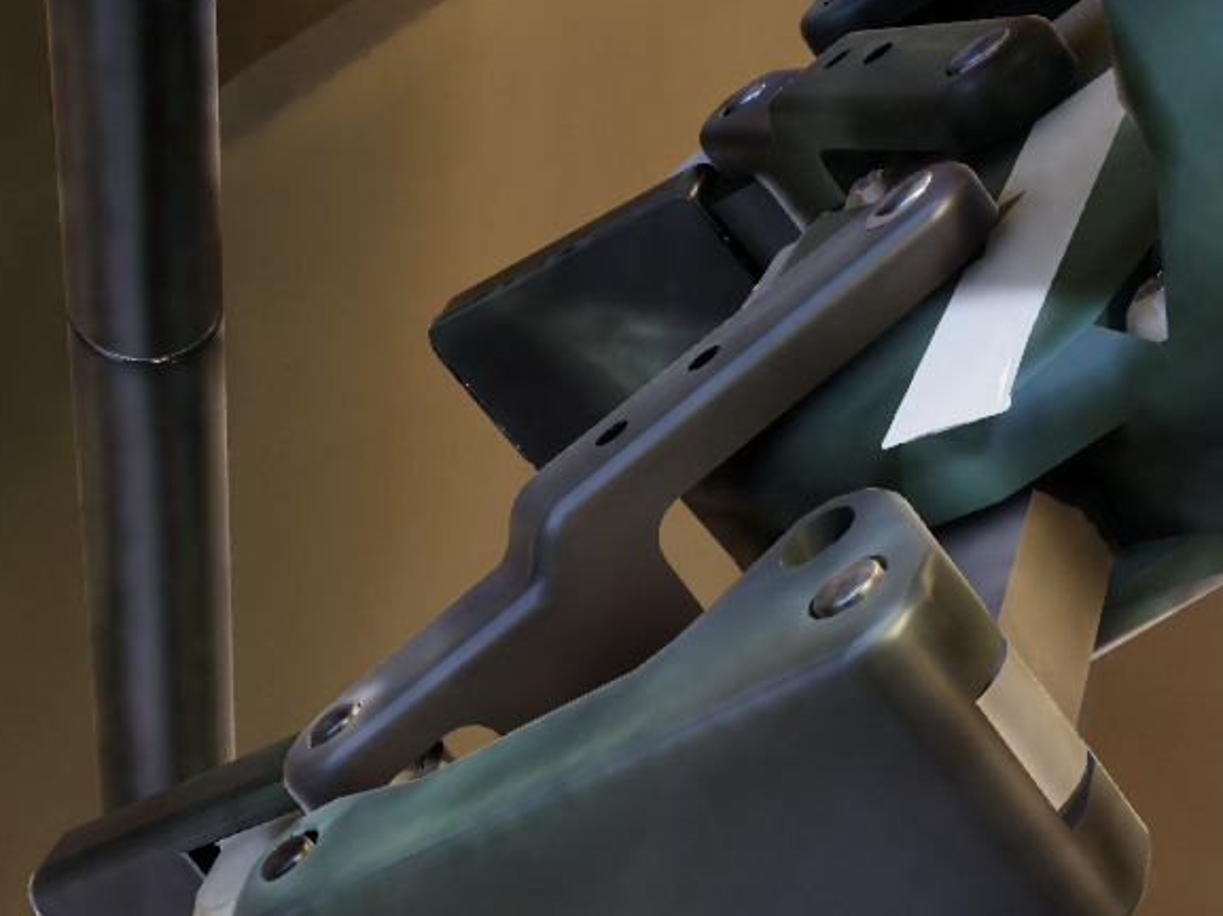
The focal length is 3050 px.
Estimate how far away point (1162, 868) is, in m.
1.398
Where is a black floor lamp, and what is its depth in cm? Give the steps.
Position in the image: (134, 79)
Opposite edges: (66, 299), (222, 289)
Size in the image = √((222 − 66)² + (299 − 289)²) = 156 px
Real size ≈ 1.4 cm
Distance from the camera = focal length × real size ÷ size in the image = 3050 × 1.4 ÷ 156 = 27.4 cm
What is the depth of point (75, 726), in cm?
66.7
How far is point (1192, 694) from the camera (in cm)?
133.6
